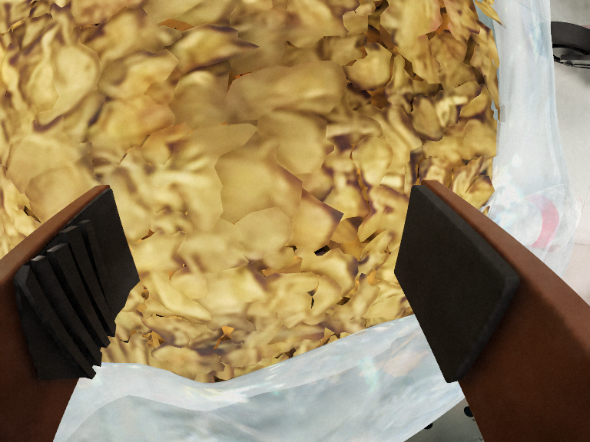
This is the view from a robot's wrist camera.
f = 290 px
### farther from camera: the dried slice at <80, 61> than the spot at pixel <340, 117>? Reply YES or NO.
NO.

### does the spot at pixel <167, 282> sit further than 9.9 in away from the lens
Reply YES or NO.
NO.

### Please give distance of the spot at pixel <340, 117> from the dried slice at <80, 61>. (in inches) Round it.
6 in.

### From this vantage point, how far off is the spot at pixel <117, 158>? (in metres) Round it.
0.13 m.

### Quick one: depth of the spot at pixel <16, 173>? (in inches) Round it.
4 in.

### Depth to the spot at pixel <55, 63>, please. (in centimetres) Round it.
10 cm.

